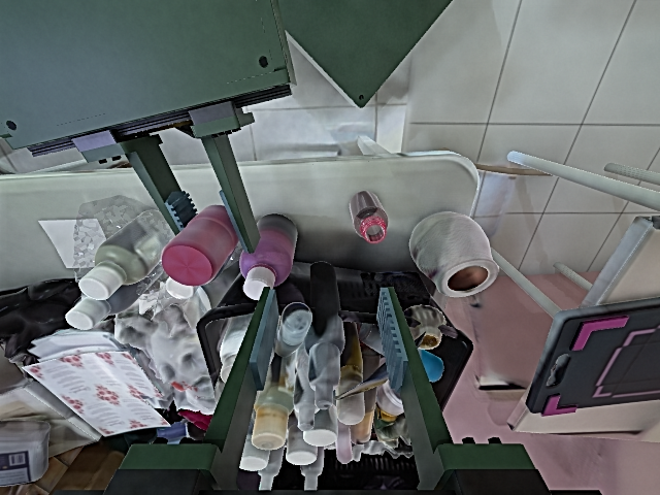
[INFO] viewer distance to the black case located at x=590, y=338 (metres): 0.40
[INFO] camera range to the floral printed sheets located at x=103, y=376 (metres): 0.43
[INFO] line length the black case located at x=590, y=338 to the floral printed sheets located at x=103, y=376 (metres): 0.77
